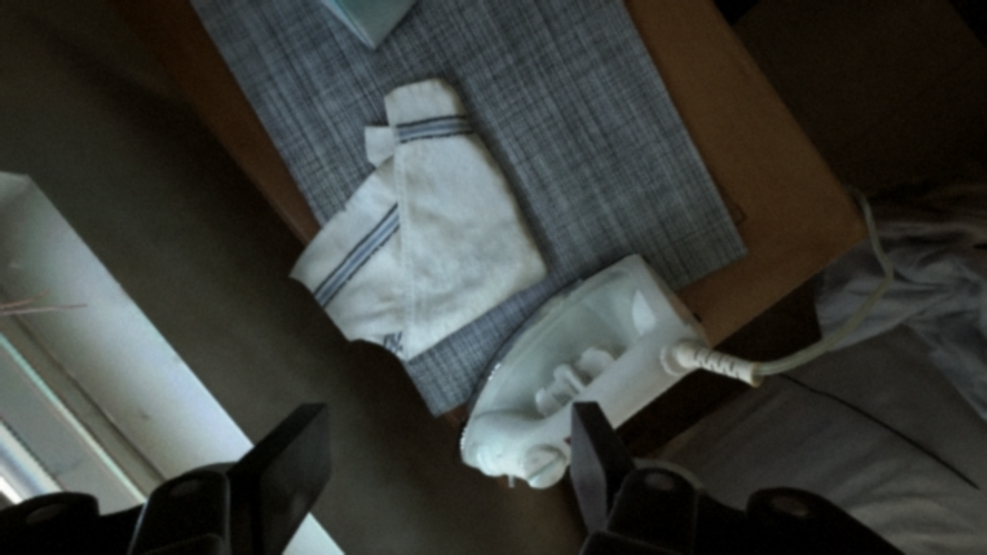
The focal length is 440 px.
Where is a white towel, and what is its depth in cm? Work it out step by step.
Location: (407, 267)
Edge pixels: (303, 283), (498, 166)
Size in the image = √((498 - 303)² + (283 - 166)²) = 227 px
Real size ≈ 21.1 cm
Distance = focal length × real size / size in the image = 440 × 21.1 / 227 = 40.9 cm
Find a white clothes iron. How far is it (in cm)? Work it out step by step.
Location: (608, 361)
Edge pixels: (458, 431), (698, 316)
Size in the image = √((698 - 458)² + (431 - 316)²) = 266 px
Real size ≈ 22.8 cm
Distance = focal length × real size / size in the image = 440 × 22.8 / 266 = 37.7 cm
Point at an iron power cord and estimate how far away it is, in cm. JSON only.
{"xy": [771, 369], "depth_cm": 24.6}
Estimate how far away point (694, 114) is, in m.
0.392
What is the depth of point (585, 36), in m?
0.386
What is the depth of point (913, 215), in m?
0.573
